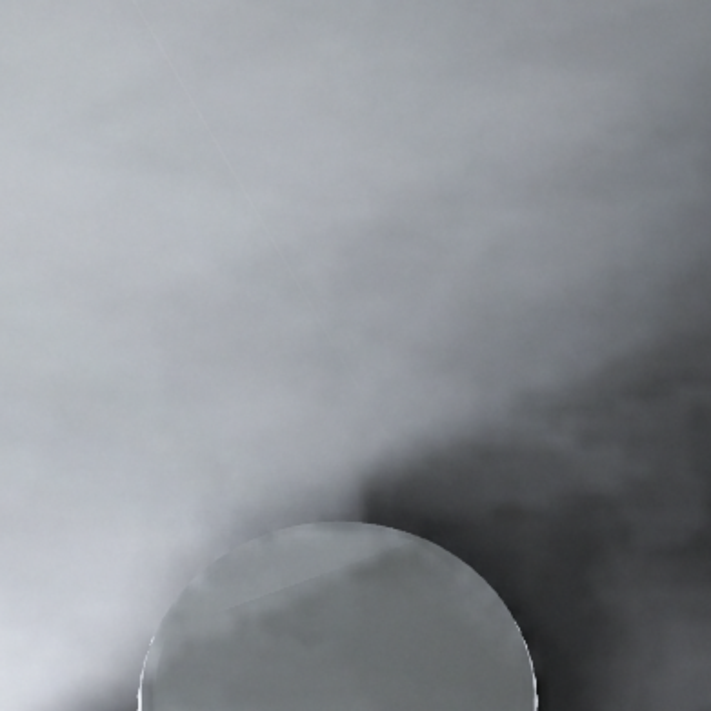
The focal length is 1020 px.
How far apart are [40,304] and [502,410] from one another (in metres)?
0.027

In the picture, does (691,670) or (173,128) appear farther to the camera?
(691,670)

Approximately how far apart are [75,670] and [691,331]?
0.167ft

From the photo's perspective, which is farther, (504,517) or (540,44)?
(504,517)

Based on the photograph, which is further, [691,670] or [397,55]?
[691,670]

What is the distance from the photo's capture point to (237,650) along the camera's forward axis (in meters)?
0.055

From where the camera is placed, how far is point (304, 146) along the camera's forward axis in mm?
48

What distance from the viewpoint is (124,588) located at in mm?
70

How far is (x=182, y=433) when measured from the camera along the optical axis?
61 mm

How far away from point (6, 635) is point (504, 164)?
50 millimetres

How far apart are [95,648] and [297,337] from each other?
1.30 inches

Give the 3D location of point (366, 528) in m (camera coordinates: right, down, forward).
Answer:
(0.001, 0.010, 0.062)

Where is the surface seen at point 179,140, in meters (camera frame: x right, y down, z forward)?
(-0.008, -0.010, 0.048)

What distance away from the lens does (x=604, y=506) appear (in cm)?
6.5

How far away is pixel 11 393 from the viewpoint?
0.193ft

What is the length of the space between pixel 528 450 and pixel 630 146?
0.021m

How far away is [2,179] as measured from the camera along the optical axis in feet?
0.163

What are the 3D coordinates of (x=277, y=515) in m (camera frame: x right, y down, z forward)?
(-0.005, 0.010, 0.065)

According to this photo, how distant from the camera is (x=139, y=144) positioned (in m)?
0.048

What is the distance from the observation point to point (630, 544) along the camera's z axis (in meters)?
0.067
